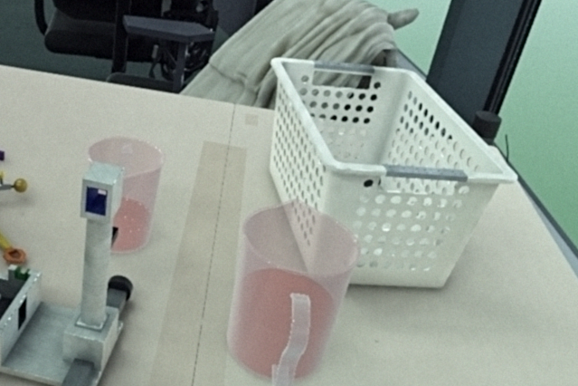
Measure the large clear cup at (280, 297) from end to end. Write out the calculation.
Actual span: about 14.5 cm
Opposite edges: (253, 373), (313, 207)
Apparent span = sqrt((313 - 253)^2 + (373 - 207)^2) = 177 px
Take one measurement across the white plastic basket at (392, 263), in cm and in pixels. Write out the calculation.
Actual span: about 28.8 cm
Opposite edges: (271, 65), (459, 255)
Apparent span = sqrt((459 - 271)^2 + (255 - 65)^2) = 267 px
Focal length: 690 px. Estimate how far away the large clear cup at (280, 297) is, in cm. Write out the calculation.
Depth = focal length * actual span / apparent span = 690 * 14.5 / 177 = 56.5 cm
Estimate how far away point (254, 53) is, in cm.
144.6
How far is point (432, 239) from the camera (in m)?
0.662
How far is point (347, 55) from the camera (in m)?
1.337
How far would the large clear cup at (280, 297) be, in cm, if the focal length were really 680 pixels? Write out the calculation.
Depth = focal length * actual span / apparent span = 680 * 14.5 / 177 = 55.7 cm
